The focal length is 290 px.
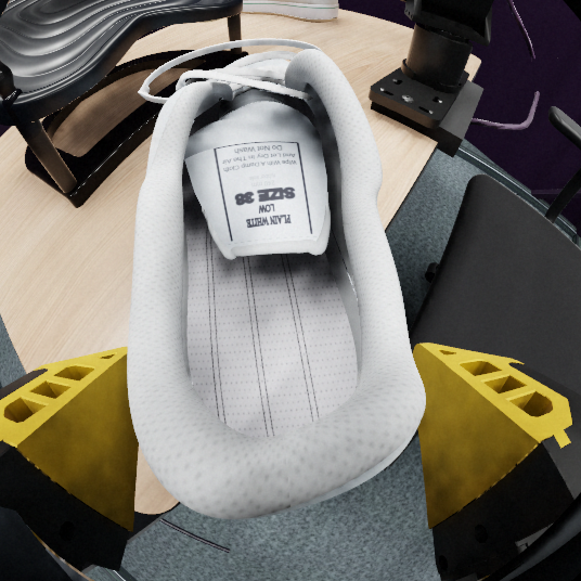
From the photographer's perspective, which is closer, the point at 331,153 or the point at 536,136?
the point at 331,153

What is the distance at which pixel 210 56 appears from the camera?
0.256m

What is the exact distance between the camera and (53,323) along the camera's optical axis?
143 millimetres

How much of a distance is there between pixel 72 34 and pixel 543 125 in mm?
1538

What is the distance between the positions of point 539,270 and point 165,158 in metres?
0.511

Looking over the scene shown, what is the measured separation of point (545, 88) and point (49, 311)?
5.115 ft

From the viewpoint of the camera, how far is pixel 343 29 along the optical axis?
1.117 feet

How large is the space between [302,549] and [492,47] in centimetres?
189.1

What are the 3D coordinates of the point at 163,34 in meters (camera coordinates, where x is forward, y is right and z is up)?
(0.362, -0.250, 0.503)

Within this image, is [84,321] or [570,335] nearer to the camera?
[84,321]

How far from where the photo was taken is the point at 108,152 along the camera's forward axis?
0.185 metres

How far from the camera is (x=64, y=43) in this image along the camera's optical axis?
10.9 cm

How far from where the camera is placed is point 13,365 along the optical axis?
0.672m

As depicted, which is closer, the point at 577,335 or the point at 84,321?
the point at 84,321

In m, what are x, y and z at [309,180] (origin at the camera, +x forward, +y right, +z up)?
(0.106, 0.007, 0.043)

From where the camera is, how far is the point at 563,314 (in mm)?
308

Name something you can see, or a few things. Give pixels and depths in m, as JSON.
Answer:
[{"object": "white sneaker", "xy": [270, 306], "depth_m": 0.123}, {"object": "shoe rack", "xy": [57, 60], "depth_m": 0.107}]

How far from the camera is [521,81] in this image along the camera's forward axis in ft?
2.287
